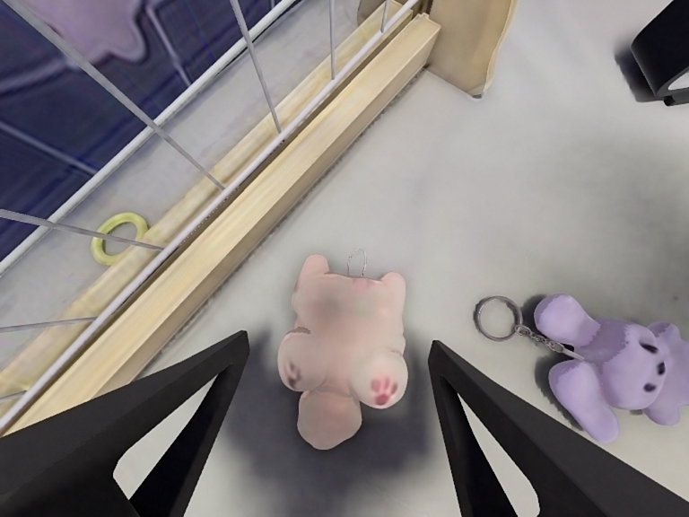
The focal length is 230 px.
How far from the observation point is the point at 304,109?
0.14m

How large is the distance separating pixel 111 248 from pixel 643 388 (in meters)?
0.34

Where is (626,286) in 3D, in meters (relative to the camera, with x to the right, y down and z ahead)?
(0.194, 0.019, 0.156)

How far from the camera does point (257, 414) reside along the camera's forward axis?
0.15 m

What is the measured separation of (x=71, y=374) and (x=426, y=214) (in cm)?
23.6

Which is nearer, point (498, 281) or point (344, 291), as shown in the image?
point (344, 291)

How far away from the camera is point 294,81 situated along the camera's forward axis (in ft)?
0.66

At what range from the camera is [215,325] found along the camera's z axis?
0.16 meters

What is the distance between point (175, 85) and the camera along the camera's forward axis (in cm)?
18.9

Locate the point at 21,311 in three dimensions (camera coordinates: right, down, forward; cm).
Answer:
(-23.3, 3.8, 16.4)

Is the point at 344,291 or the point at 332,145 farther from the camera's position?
the point at 332,145

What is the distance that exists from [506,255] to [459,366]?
11.9 centimetres

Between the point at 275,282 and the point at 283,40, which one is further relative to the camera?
the point at 283,40

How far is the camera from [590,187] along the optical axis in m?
0.17

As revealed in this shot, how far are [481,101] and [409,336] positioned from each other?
200 millimetres

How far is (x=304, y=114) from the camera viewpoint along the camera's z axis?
0.14m

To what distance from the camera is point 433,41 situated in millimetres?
175
